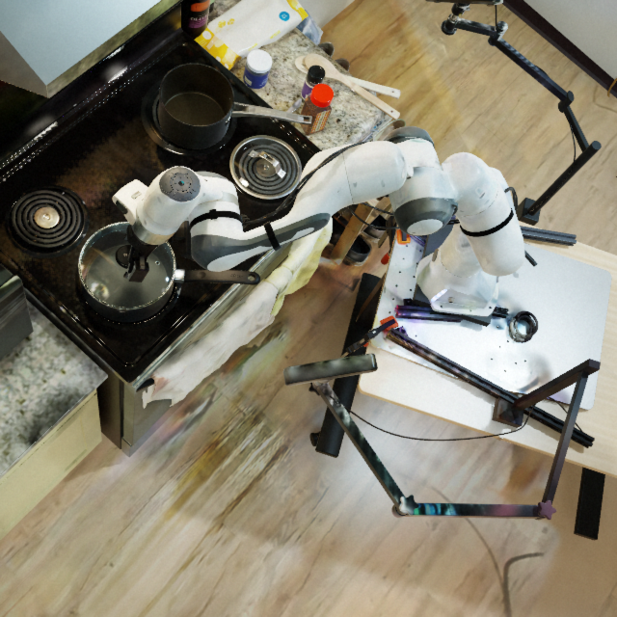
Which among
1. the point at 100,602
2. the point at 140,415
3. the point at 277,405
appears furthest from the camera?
the point at 277,405

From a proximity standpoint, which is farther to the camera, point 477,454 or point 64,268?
point 477,454

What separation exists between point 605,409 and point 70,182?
146.8 cm

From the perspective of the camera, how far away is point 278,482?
273.5cm

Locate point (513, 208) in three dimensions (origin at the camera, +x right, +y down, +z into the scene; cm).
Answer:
(45.1, -22.0, 185.8)

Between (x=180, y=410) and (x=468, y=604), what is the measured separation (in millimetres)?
1121

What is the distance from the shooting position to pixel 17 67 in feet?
3.76

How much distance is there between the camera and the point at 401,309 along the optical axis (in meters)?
2.17

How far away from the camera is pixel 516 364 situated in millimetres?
2191

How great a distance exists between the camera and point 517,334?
219.1cm

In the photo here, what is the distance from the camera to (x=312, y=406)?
284.8 cm

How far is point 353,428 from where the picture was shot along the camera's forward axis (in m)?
1.64

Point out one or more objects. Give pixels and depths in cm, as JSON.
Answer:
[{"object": "wooden spatula", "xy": [331, 68], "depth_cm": 228.3}, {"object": "red capped spice jar", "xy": [321, 114], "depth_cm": 212.6}, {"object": "dark pot", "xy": [199, 98], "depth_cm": 210.2}, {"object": "white towel", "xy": [195, 367], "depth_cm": 198.8}, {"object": "wooden utensil", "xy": [378, 90], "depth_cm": 229.9}, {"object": "black saucepan", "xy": [195, 276], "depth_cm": 185.3}]

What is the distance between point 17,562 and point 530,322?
64.36 inches

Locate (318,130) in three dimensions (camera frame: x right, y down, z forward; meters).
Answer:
(0.026, -0.465, 2.206)

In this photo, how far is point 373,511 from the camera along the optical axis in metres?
2.77

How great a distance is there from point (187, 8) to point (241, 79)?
8.90 inches

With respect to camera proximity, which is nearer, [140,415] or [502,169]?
[140,415]
